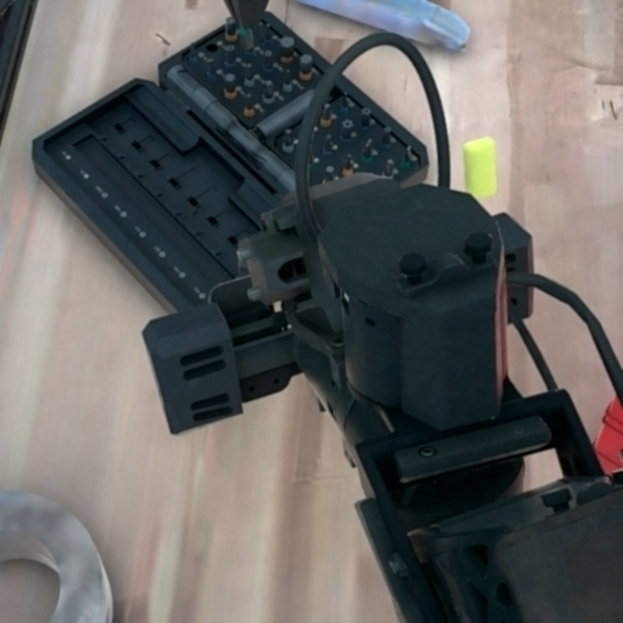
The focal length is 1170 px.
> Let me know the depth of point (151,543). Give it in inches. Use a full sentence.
Relative to the camera, point (151,543) sits at a depth of 22.8 inches.
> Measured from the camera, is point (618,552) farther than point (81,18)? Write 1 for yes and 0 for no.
0
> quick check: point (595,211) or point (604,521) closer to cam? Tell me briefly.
Depth-wise, of point (595,211) and point (604,521), the nearer is point (604,521).
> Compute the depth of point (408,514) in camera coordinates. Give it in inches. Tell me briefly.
The depth of point (408,514) is 16.9 inches.
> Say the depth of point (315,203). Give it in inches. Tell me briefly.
Looking through the camera, point (315,203) is about 18.2 inches away.
